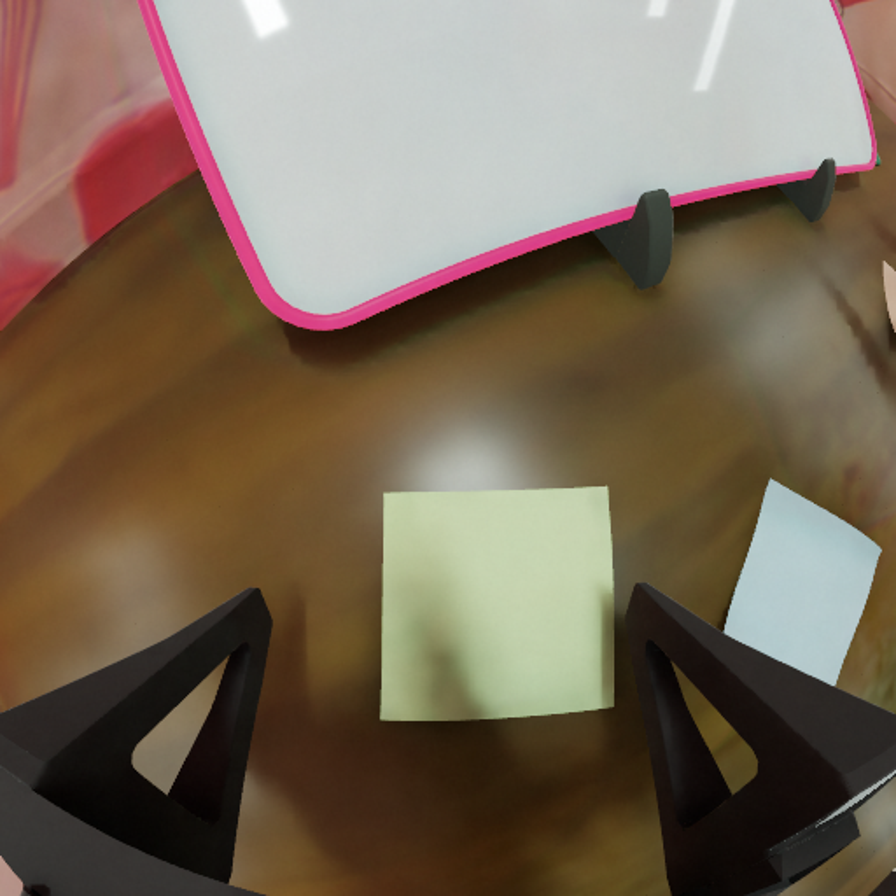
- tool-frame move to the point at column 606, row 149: 5.9 centimetres to the right, 12.6 centimetres up, 9.2 centimetres forward.
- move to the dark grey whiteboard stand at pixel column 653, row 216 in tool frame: 7.3 centimetres to the right, 10.0 centimetres up, 7.9 centimetres forward.
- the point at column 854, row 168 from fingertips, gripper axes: 26.8 centimetres to the right, 18.0 centimetres up, 15.1 centimetres forward.
